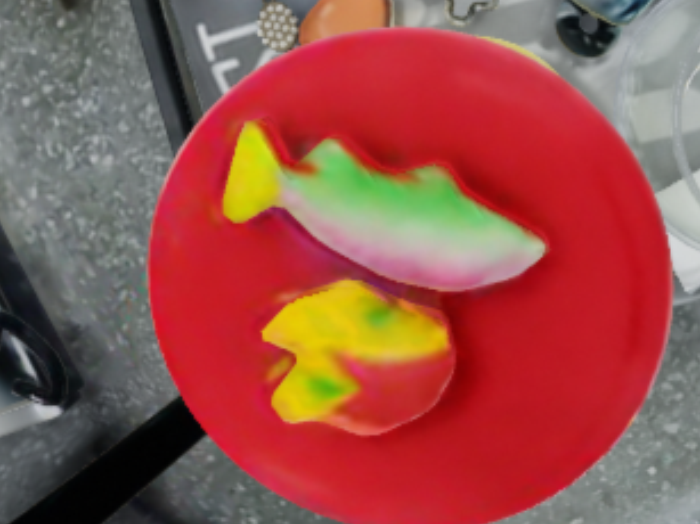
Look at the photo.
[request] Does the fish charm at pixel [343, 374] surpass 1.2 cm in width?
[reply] Yes.
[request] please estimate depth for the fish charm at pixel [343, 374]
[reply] 5 in.
